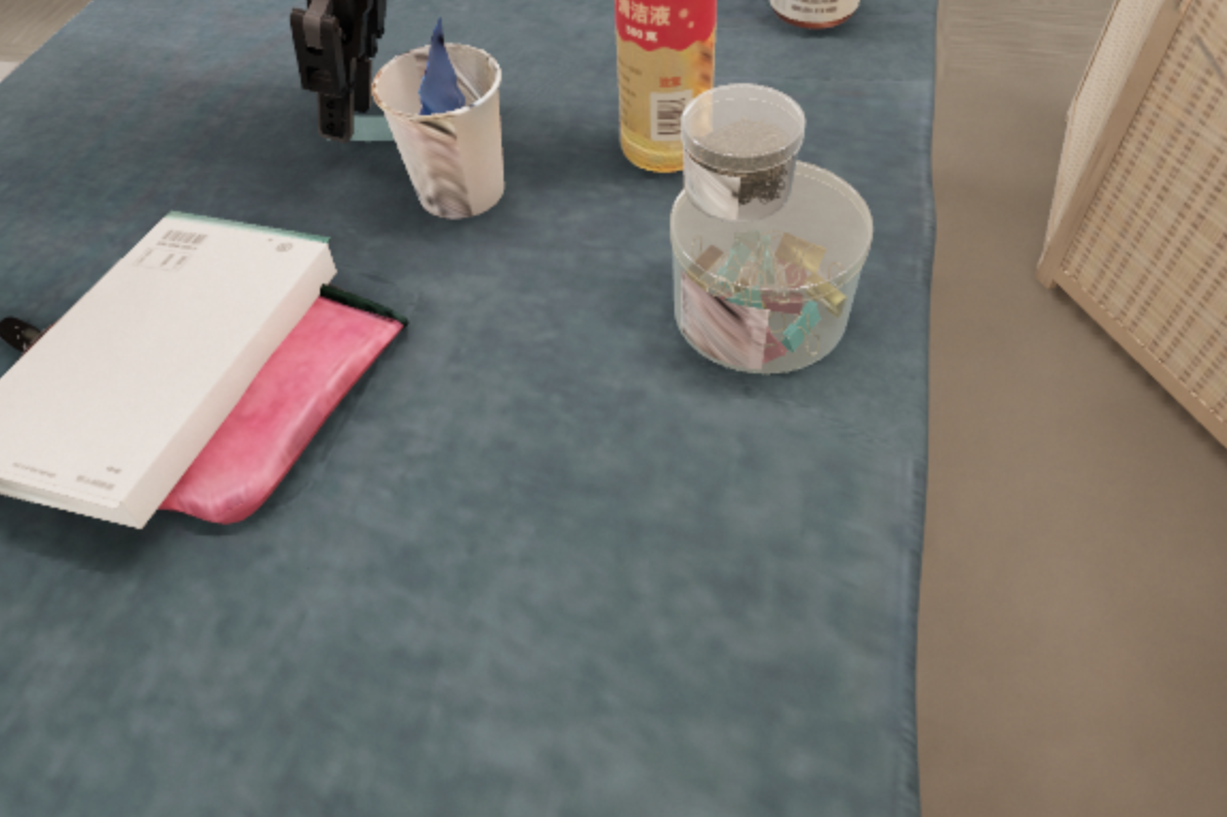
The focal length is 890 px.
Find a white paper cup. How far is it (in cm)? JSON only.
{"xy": [436, 163], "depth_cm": 53.9}
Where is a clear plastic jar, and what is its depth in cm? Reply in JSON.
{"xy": [792, 342], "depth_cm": 46.5}
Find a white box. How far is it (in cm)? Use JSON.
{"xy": [182, 310], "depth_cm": 48.7}
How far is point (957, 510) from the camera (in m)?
1.268
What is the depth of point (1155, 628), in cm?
114.9
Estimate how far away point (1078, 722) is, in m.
1.083
